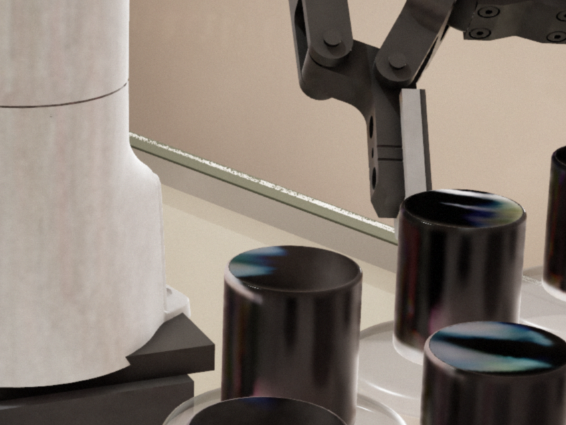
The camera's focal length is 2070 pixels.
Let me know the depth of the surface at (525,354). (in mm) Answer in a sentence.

In this image, the depth of the surface at (525,354) is roughly 382 mm.

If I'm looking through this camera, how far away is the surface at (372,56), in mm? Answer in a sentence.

The estimated depth of the surface at (372,56) from the camera is 577 mm.

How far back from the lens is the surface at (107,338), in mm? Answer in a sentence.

The depth of the surface at (107,338) is 1042 mm.

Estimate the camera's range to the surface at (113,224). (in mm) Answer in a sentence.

In this image, the depth of the surface at (113,224) is roughly 1040 mm.

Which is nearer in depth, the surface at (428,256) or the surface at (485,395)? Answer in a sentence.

For the surface at (428,256) versus the surface at (485,395), closer to the camera is the surface at (485,395).

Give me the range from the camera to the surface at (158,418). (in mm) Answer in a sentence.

From the lens, the surface at (158,418) is about 1059 mm away.

